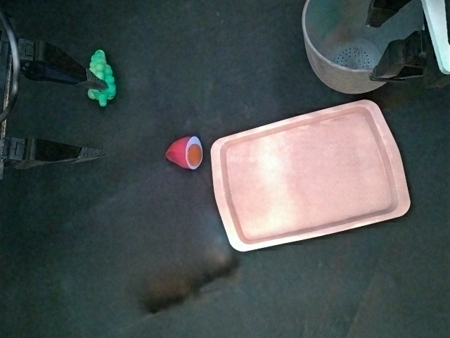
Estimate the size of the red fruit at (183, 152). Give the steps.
Real size: about 4.7 cm
Opposite edges: (166, 152), (202, 152)
Apparent size = 202 - 166 = 36 px
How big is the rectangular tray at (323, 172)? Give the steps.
Real size: about 22.8 cm
Opposite edges: (216, 199), (400, 153)
Apparent size = sqrt((400 - 216)^2 + (199 - 153)^2) = 190 px
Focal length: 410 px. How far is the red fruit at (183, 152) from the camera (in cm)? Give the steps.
Distance from the camera = focal length * real size / apparent size = 410 * 4.7 / 36 = 53.5 cm
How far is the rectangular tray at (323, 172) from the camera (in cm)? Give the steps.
Distance from the camera = focal length * real size / apparent size = 410 * 22.8 / 190 = 49.2 cm
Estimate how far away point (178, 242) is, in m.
0.524
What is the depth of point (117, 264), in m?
0.534
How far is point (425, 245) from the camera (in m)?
0.465
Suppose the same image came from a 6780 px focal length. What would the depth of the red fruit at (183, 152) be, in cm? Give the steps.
Distance from the camera = focal length * real size / apparent size = 6780 * 4.7 / 36 = 885.2 cm
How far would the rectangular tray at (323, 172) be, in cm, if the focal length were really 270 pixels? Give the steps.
Distance from the camera = focal length * real size / apparent size = 270 * 22.8 / 190 = 32.4 cm
